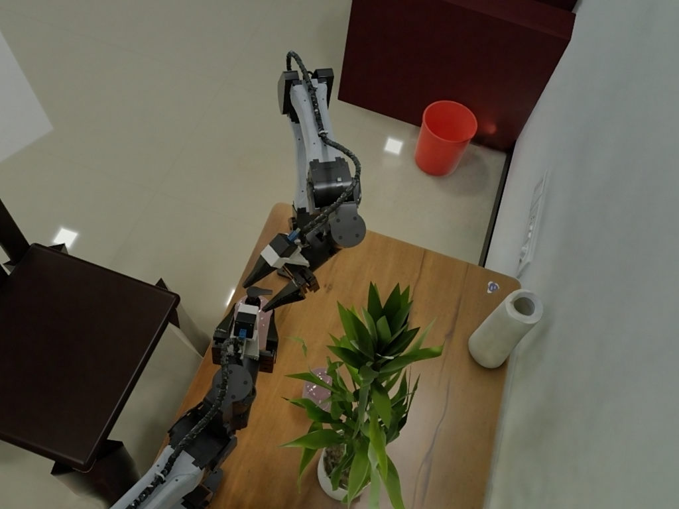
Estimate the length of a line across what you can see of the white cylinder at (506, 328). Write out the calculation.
True size ≈ 7.6 cm
Opposite edges: (490, 314), (520, 340)
Size in pixels = √((520 - 490)² + (340 - 314)²) = 40 px
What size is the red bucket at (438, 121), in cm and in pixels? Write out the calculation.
True size ≈ 29.1 cm
Opposite edges: (424, 172), (459, 103)
Size in pixels = √((459 - 424)² + (172 - 103)²) = 77 px
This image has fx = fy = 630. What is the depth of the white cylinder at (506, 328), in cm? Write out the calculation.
Depth = focal length × true size / size in pixels = 630 × 7.6 / 40 = 119.7 cm
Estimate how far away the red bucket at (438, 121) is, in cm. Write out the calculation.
Depth = focal length × true size / size in pixels = 630 × 29.1 / 77 = 238.1 cm
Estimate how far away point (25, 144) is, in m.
2.337
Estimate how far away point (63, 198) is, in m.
2.240
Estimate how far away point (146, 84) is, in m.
2.548
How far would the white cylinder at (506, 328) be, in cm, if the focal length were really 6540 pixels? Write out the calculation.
Depth = focal length × true size / size in pixels = 6540 × 7.6 / 40 = 1242.6 cm
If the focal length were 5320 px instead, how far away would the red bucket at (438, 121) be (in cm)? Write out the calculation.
Depth = focal length × true size / size in pixels = 5320 × 29.1 / 77 = 2010.5 cm
